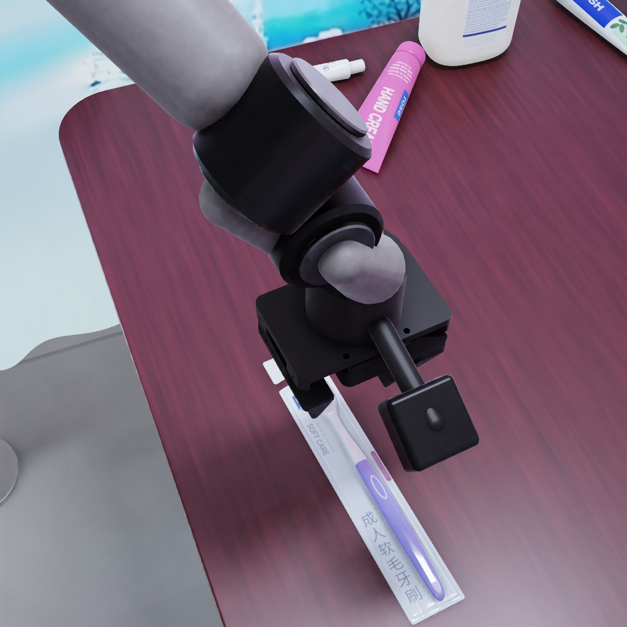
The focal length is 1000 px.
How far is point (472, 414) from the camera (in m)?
0.732
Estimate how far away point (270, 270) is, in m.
0.810
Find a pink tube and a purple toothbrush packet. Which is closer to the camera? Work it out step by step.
Pink tube: pixel (381, 97), depth ≈ 90.7 cm
Purple toothbrush packet: pixel (409, 553), depth ≈ 65.5 cm
Compare the depths: 65.5 < 90.7
Closer to the camera: purple toothbrush packet
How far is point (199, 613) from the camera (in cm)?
139.3
